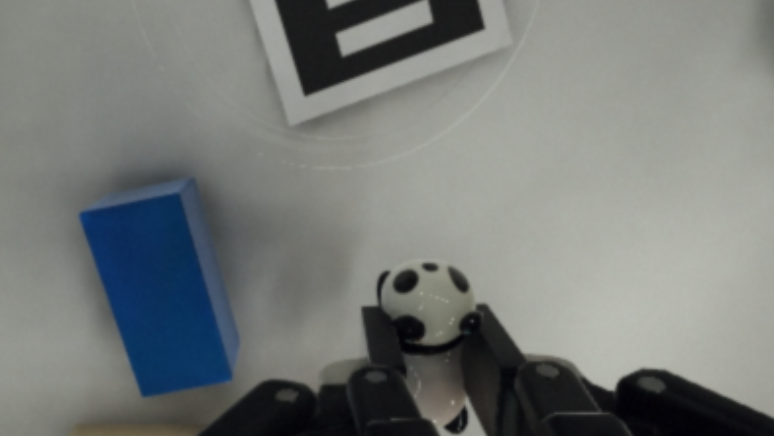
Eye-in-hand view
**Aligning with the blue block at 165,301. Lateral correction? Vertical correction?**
7.3 centimetres left; 0.4 centimetres up

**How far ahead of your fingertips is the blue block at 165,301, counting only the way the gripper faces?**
1.7 centimetres

